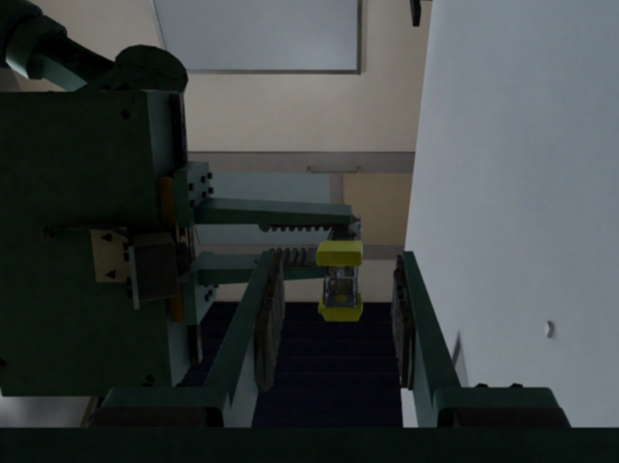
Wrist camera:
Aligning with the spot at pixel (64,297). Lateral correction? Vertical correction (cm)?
13.3 to the left, then 3.7 down
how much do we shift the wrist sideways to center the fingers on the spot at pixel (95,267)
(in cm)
11.5 to the left
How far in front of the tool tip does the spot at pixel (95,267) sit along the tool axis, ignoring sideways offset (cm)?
4.6
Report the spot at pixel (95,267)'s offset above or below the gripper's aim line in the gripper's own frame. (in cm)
2.1 down
